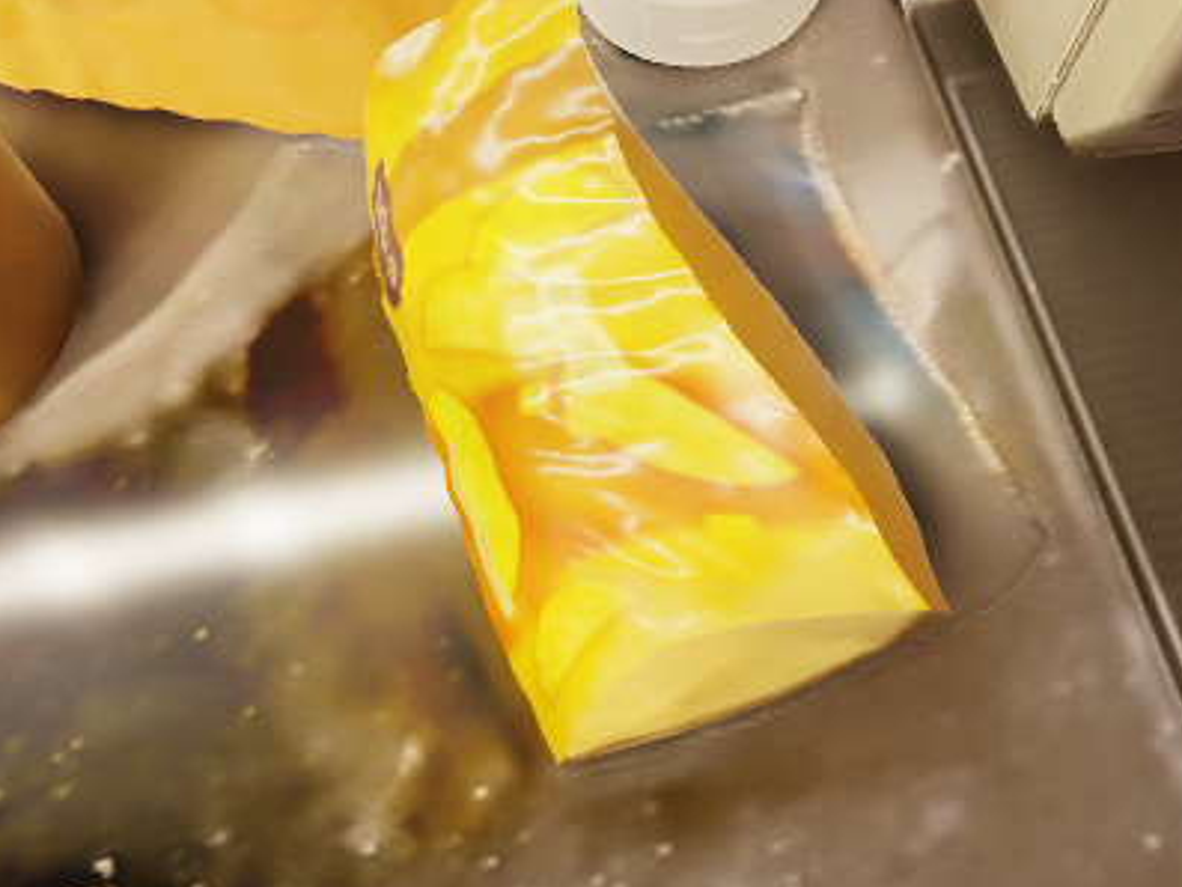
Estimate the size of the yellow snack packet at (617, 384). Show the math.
True size ≈ 19.0 cm
Edge pixels: (447, 15), (764, 702)
Apparent size = √((764 - 447)² + (702 - 15)²) = 757 px
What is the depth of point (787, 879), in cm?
21.5
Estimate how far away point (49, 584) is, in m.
0.246
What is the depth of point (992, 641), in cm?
23.3
